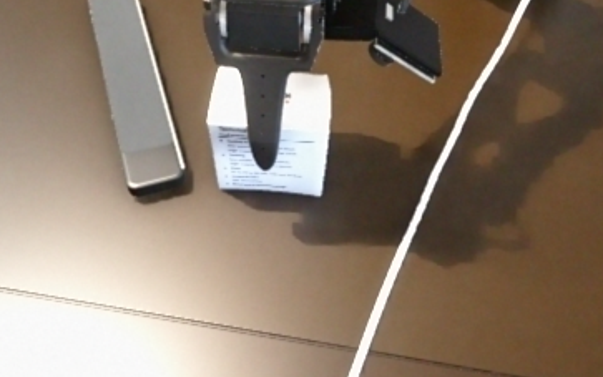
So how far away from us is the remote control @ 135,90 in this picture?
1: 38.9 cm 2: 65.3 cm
1
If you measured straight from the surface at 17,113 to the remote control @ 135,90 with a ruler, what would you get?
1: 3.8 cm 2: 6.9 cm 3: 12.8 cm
2
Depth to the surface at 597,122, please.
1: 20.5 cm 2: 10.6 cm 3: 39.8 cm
3
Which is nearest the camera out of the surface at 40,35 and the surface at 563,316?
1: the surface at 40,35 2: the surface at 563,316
2
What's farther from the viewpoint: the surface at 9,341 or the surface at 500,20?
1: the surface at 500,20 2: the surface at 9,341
1
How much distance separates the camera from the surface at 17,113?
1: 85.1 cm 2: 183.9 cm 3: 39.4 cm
3
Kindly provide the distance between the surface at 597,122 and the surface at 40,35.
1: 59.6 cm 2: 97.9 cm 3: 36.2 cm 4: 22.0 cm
3
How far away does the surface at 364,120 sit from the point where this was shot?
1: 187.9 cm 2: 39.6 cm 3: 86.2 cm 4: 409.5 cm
2
